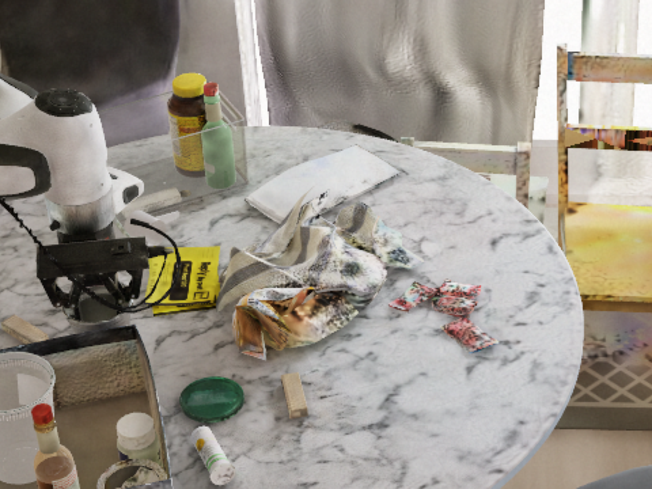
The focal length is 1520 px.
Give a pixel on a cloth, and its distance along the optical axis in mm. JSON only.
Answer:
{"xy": [356, 235], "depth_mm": 2278}

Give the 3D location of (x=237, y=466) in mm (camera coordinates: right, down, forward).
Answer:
(-114, 285, 1942)

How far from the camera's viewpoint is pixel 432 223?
236.5 centimetres

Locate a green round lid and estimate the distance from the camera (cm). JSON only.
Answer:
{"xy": [194, 402], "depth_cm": 203.8}

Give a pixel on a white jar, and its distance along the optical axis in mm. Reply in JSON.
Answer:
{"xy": [155, 448], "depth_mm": 1879}

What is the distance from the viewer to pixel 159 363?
212.1 cm

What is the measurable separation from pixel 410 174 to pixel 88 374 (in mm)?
704

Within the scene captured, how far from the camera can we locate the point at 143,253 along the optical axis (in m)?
1.894

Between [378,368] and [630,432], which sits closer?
[378,368]

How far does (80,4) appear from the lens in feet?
11.138

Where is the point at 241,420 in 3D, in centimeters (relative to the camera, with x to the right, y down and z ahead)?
(-11.3, 23.4, 201.4)

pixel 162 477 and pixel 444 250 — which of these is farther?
pixel 444 250

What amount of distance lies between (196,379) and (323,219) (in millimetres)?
353

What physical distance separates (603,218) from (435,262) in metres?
1.066

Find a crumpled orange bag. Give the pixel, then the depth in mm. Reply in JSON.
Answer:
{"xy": [318, 318], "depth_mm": 2142}

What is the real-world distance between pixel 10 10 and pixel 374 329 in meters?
1.605

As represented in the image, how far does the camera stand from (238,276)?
2.181 meters

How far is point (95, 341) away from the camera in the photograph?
2.006 meters

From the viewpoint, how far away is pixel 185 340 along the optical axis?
2160 mm

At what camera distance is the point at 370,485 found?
1.902m

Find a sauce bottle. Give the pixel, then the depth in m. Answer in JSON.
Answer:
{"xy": [50, 453], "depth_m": 1.803}
